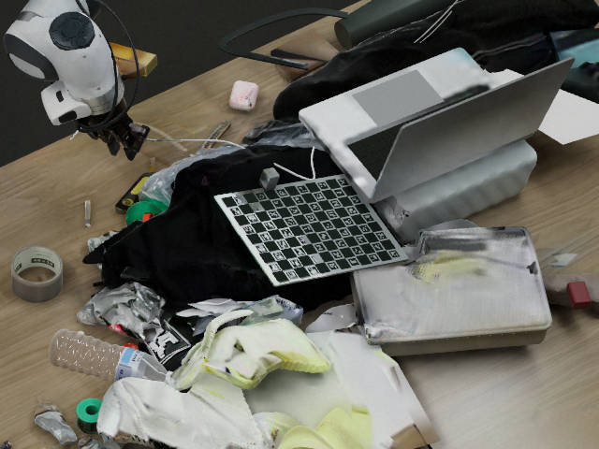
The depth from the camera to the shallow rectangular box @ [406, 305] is 3.69 metres.
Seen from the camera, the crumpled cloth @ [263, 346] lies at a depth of 3.57 metres.
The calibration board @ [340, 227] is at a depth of 3.76 metres.
